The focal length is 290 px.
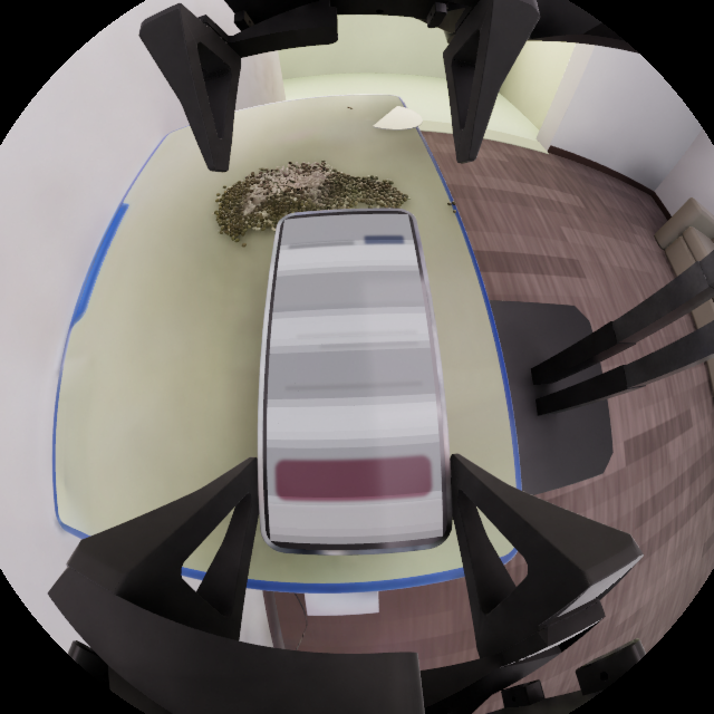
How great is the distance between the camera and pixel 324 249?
13.2cm

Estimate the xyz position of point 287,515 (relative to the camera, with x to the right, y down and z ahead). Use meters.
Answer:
(-0.027, 0.061, 0.096)

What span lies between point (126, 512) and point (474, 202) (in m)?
1.72

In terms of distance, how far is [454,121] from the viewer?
90mm

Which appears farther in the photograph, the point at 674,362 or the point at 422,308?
the point at 674,362

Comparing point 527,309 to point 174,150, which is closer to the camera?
point 174,150

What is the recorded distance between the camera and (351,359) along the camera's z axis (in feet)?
0.38

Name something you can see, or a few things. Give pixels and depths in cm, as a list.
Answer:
- striped gray slab [333,315]: 12.1 cm

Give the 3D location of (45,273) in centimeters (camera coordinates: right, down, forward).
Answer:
(-36.6, -9.8, 18.0)

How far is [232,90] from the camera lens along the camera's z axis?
8.4 cm

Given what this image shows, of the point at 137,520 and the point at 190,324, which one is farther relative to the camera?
the point at 190,324

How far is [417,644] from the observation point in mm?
674

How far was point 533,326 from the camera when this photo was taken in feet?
2.62

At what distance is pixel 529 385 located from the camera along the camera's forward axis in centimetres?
73.8

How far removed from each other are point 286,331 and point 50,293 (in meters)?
0.35

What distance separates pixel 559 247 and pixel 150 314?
1759 millimetres

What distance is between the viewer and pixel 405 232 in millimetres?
135

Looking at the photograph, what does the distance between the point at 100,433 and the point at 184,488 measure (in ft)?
0.36
